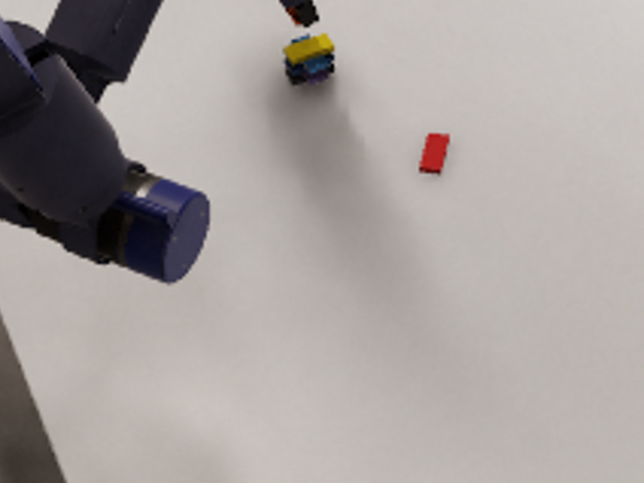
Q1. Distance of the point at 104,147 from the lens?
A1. 0.95 meters

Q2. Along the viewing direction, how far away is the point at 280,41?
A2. 1.47 meters

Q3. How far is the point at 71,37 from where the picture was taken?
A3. 1.07 meters

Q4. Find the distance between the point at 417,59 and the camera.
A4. 1.44 meters

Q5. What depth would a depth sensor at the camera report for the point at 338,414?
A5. 1.20 meters

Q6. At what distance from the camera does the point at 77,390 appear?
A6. 1.23 meters

